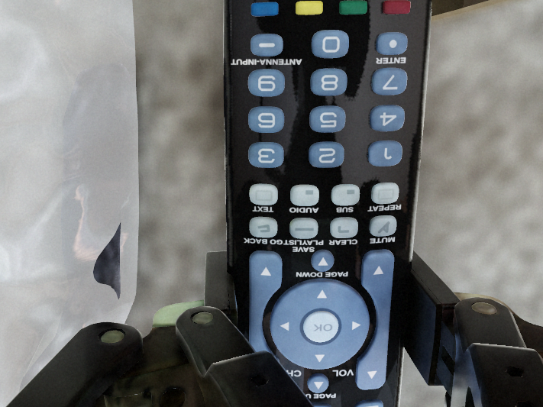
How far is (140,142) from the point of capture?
6.90 inches

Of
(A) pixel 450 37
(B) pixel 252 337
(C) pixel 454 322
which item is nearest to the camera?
(C) pixel 454 322

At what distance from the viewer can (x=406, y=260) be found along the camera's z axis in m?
0.149

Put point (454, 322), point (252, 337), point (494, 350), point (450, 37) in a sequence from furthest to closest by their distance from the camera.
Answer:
point (450, 37) → point (252, 337) → point (454, 322) → point (494, 350)

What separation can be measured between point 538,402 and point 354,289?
0.061m

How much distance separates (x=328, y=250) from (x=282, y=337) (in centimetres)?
2.6

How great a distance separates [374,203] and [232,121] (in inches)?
1.56

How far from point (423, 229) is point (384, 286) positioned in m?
0.055

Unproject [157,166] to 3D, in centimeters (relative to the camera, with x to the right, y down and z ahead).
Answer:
(-3.6, -1.1, 17.8)

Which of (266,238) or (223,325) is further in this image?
(266,238)

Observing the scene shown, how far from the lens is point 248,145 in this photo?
13.7 cm

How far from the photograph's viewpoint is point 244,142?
136 mm

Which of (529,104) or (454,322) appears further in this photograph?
(529,104)

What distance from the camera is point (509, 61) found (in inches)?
7.19

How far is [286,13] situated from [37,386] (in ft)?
0.297

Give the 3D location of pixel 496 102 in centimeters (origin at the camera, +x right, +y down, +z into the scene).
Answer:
(7.1, -3.2, 18.6)

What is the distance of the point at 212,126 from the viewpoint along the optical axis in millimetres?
177

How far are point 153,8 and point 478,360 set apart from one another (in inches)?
4.91

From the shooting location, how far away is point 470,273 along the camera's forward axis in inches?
8.05

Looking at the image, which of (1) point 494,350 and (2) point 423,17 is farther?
(2) point 423,17

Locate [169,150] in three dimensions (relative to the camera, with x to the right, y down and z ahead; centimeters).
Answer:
(-3.2, -1.6, 17.7)

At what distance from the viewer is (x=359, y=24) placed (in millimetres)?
129

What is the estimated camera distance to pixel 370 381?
15.5cm
